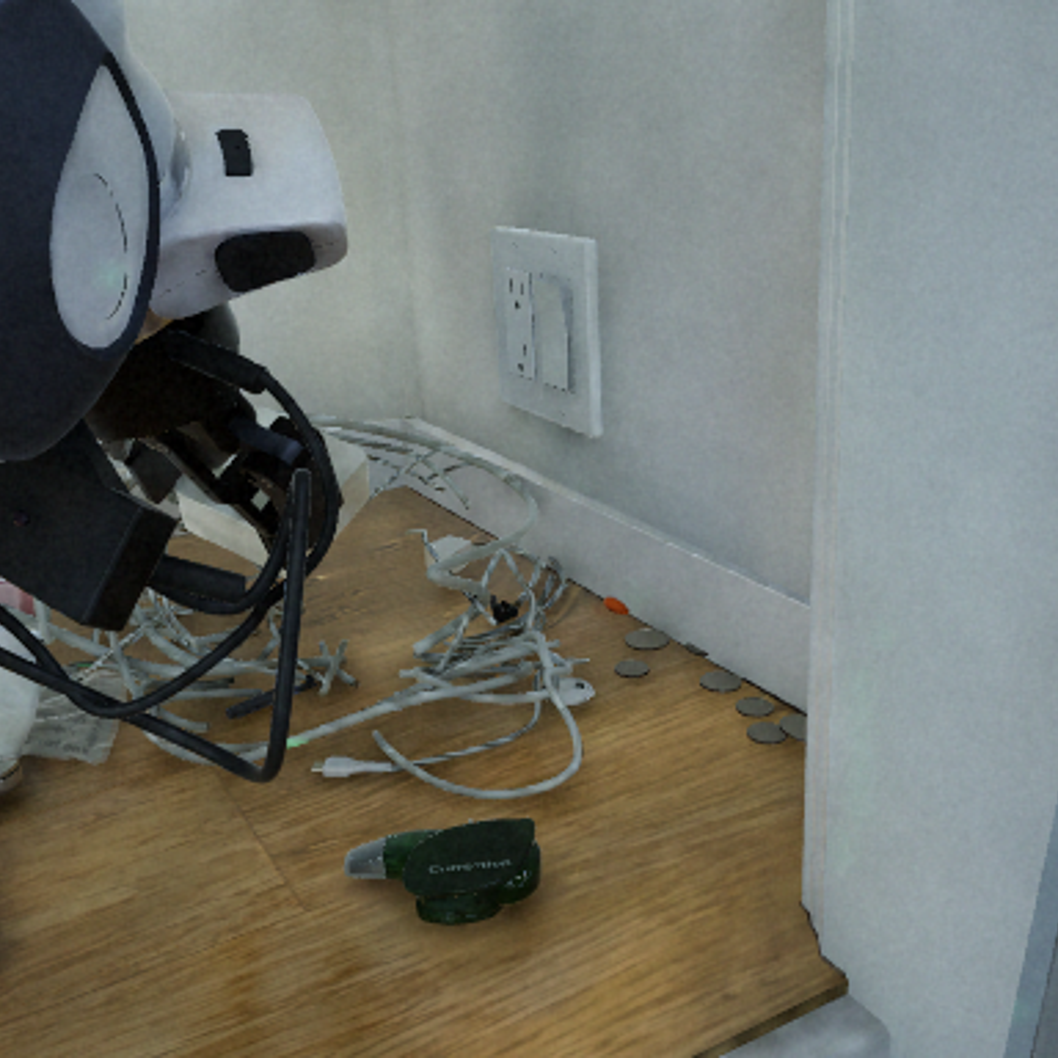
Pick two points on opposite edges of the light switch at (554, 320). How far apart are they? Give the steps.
Physical span: about 6.3 cm
Opposite edges: (550, 281), (562, 387)
Span in the image = sqrt((562 - 550)^2 + (387 - 281)^2) = 107 px
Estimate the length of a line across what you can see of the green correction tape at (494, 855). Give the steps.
Physical span: about 3.8 cm
Opposite edges: (436, 829), (455, 925)
Span in the image = sqrt((455 - 436)^2 + (925 - 829)^2) = 98 px
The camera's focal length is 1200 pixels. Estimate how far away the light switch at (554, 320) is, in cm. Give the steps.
Depth = focal length * physical span / span in the image = 1200 * 6.3 / 107 = 70.7 cm
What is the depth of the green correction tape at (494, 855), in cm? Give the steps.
Depth = focal length * physical span / span in the image = 1200 * 3.8 / 98 = 46.5 cm
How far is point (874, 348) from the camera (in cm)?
33.9
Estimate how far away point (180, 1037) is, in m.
0.411
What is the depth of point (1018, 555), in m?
0.311
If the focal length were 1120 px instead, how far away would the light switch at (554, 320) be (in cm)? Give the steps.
Depth = focal length * physical span / span in the image = 1120 * 6.3 / 107 = 65.9 cm
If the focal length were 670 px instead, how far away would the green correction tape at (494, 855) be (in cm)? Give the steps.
Depth = focal length * physical span / span in the image = 670 * 3.8 / 98 = 26.0 cm
